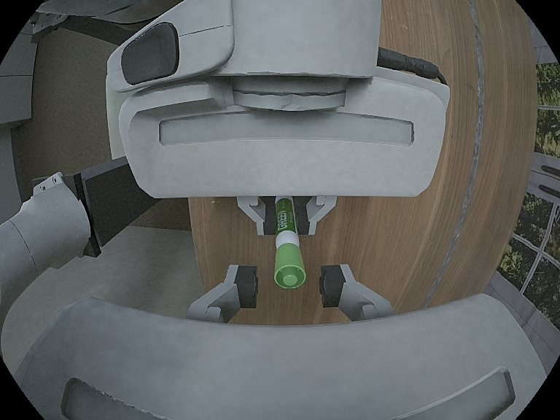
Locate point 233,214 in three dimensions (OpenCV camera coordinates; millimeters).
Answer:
(-66, 7, 305)

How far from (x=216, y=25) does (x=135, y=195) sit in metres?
0.527

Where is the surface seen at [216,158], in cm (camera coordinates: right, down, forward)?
(-3.4, -2.8, 11.3)

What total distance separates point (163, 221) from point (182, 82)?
54.16 inches

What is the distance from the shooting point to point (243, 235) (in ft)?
1.041

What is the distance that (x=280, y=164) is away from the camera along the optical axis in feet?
0.381

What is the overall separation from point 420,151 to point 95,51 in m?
1.808

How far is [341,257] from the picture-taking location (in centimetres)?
33.3

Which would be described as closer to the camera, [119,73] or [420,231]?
[119,73]

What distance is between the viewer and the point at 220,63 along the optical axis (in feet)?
0.209

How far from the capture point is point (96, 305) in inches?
2.40

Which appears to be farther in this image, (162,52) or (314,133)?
(314,133)

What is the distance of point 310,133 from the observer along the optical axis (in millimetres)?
107

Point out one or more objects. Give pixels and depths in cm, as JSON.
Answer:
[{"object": "green marker cap", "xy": [287, 265], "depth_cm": 11.0}]

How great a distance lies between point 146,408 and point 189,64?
0.370 feet

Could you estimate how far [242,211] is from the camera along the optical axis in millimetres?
303

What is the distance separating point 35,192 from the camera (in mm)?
262
